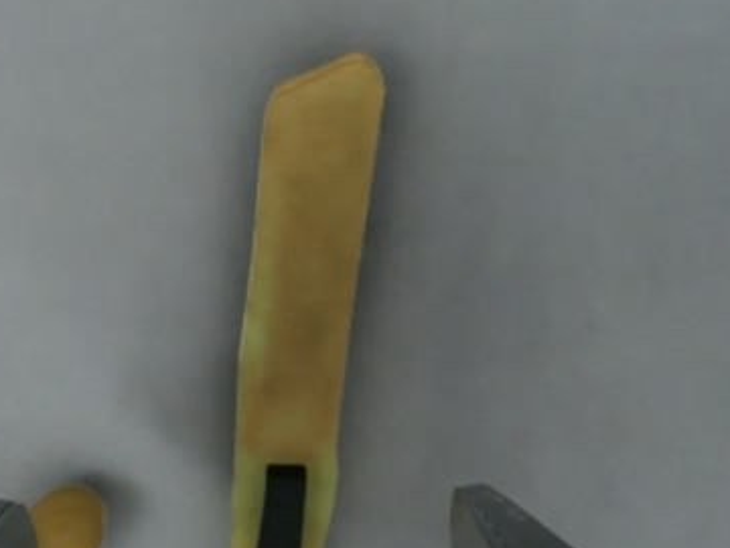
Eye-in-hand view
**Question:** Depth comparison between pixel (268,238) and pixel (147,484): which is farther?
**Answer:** pixel (147,484)

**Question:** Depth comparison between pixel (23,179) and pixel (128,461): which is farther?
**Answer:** pixel (128,461)

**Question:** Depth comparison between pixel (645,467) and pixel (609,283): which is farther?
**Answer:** pixel (645,467)

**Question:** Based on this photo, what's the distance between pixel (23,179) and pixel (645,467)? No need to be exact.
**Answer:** roughly 4 inches

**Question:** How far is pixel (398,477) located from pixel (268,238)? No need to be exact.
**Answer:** roughly 2 inches

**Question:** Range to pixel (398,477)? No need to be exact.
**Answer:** roughly 7 inches

